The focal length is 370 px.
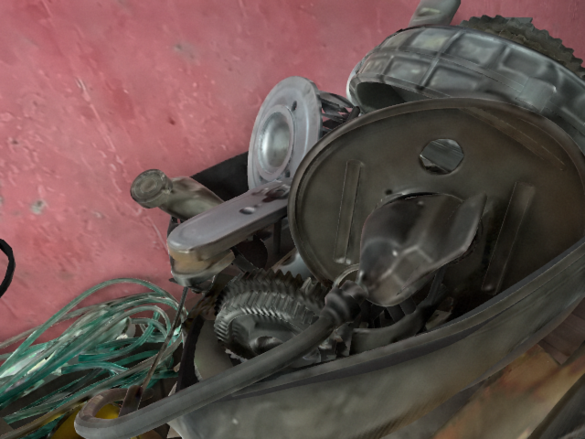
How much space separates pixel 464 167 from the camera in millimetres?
194

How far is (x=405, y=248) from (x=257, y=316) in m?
0.091

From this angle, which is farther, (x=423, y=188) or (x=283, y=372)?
(x=423, y=188)

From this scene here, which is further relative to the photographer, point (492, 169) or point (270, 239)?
point (270, 239)

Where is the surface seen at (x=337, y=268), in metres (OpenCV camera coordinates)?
(0.031, 0.033, 0.252)

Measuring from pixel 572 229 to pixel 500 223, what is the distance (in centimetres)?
3.2

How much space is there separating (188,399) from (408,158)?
6.31 inches

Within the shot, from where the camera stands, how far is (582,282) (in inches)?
6.76

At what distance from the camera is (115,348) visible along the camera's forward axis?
0.434 m

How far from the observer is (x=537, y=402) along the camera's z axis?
0.201 meters

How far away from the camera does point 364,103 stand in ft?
0.970

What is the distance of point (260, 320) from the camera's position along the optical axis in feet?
0.677

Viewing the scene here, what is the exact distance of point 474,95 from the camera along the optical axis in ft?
0.579

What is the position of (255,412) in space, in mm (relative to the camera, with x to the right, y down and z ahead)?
(-16, 85, 162)

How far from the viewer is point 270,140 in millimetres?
360

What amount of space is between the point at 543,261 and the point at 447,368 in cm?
8.8

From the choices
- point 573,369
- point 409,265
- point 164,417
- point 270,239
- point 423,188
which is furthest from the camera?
point 270,239
